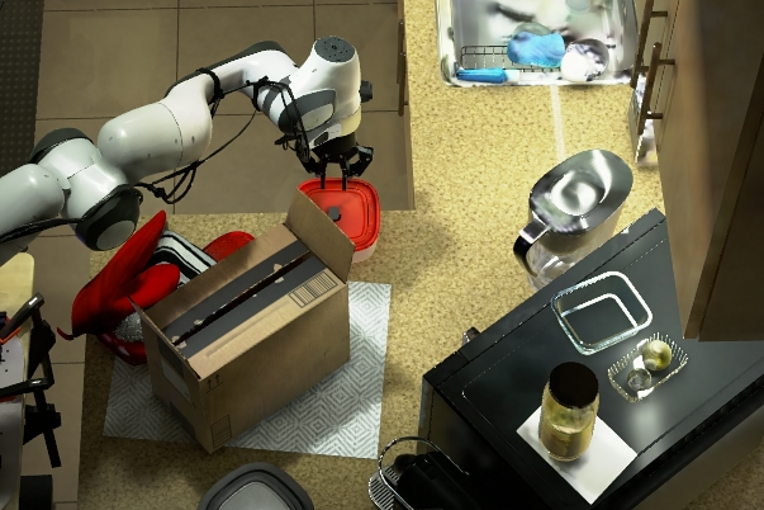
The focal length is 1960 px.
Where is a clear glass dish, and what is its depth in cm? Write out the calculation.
Position in the image: (622, 316)
Edge pixels: (564, 330), (637, 293)
Size in the image = √((637 − 564)² + (330 − 293)²) = 82 px
Real size ≈ 13.3 cm
Depth = focal length × real size ÷ size in the image = 1960 × 13.3 ÷ 82 = 317.9 cm
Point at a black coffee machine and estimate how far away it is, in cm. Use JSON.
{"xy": [420, 476], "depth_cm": 310.0}
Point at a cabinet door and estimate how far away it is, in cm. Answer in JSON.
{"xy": [711, 83], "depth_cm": 258.0}
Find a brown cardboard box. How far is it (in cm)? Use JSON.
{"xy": [289, 296], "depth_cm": 326.9}
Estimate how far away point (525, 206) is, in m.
3.672
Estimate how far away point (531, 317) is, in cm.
318.6
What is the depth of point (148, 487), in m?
3.340
